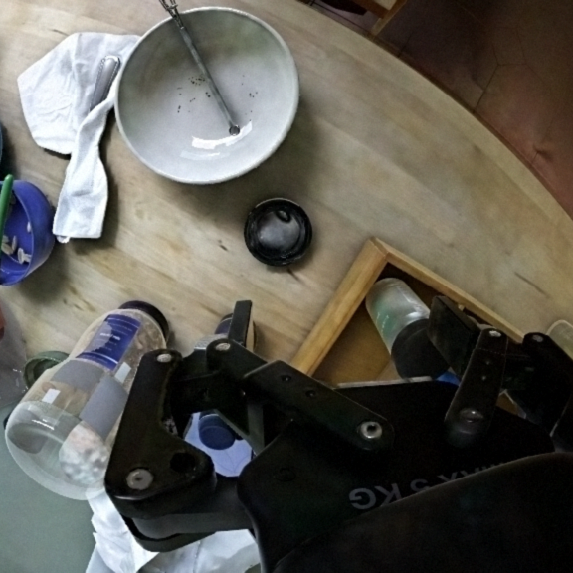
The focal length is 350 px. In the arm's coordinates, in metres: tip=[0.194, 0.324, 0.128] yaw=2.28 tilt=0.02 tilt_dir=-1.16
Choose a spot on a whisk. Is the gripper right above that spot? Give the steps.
Whisk: pixel (218, 95)
Spot straight below the gripper: (311, 237)
Error right in the image ≈ -0.076 m
Error up in the image ≈ 0.122 m
Image right, in the arm's axes = (cos(yaw), sin(yaw)) = (cos(2.28), sin(2.28)) = (-0.651, 0.759)
Image up, in the arm's axes = (-sin(yaw), cos(yaw)) = (-0.759, -0.651)
Move = error right * image right + error up * image up = -0.076 * (-0.651, 0.759) + 0.122 * (-0.759, -0.651) = (-0.043, -0.137) m
Goal = tip + move = (0.194, 0.324) + (-0.043, -0.137) = (0.151, 0.187) m
Distance to move = sqrt((-0.043)^2 + (-0.137)^2) = 0.144 m
Lined up (within 0.02 m)? 0.144 >= 0.02, so no
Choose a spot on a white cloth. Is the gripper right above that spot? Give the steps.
White cloth: pixel (50, 100)
Spot straight below the gripper: (311, 237)
Error right in the image ≈ -0.255 m
Error up in the image ≈ 0.150 m
Image right, in the arm's axes = (cos(yaw), sin(yaw)) = (cos(2.28), sin(2.28)) = (-0.651, 0.759)
Image up, in the arm's axes = (-sin(yaw), cos(yaw)) = (-0.759, -0.651)
Move = error right * image right + error up * image up = -0.255 * (-0.651, 0.759) + 0.150 * (-0.759, -0.651) = (0.052, -0.291) m
Goal = tip + move = (0.194, 0.324) + (0.052, -0.291) = (0.246, 0.033) m
Distance to move = sqrt(0.052^2 + (-0.291)^2) = 0.296 m
Lined up (within 0.02 m)? 0.296 >= 0.02, so no
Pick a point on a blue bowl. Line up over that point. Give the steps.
Blue bowl: pixel (35, 206)
Spot straight below the gripper: (311, 237)
Error right in the image ≈ -0.260 m
Error up in the image ≈ 0.045 m
Image right, in the arm's axes = (cos(yaw), sin(yaw)) = (cos(2.28), sin(2.28)) = (-0.651, 0.759)
Image up, in the arm's axes = (-sin(yaw), cos(yaw)) = (-0.759, -0.651)
Move = error right * image right + error up * image up = -0.260 * (-0.651, 0.759) + 0.045 * (-0.759, -0.651) = (0.135, -0.227) m
Goal = tip + move = (0.194, 0.324) + (0.135, -0.227) = (0.329, 0.097) m
Distance to move = sqrt(0.135^2 + (-0.227)^2) = 0.264 m
Lined up already (within 0.02 m)? 0.264 >= 0.02, so no
